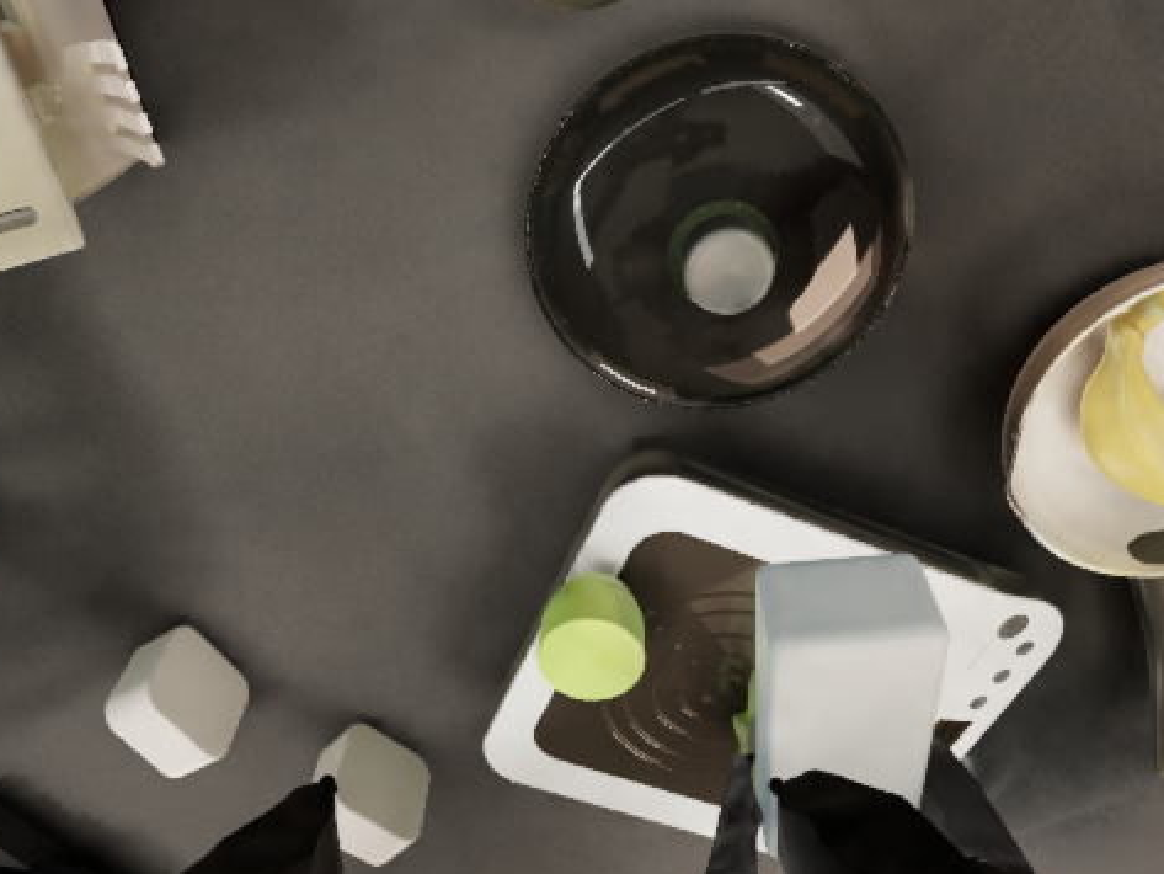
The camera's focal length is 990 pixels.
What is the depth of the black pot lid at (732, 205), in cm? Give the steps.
Real size: about 11.2 cm
Opposite edges: (578, 360), (857, 81)
Size in the image = sqrt((857 - 578)^2 + (360 - 81)^2) = 395 px
Distance = focal length * real size / size in the image = 990 * 11.2 / 395 = 28.1 cm
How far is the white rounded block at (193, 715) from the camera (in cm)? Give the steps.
Real size: about 4.9 cm
Opposite edges: (130, 659), (228, 747)
Size in the image = sqrt((228 - 130)^2 + (747 - 659)^2) = 132 px
Distance = focal length * real size / size in the image = 990 * 4.9 / 132 = 36.8 cm
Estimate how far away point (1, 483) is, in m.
0.35
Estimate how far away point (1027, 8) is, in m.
0.27
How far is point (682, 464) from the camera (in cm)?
32.4
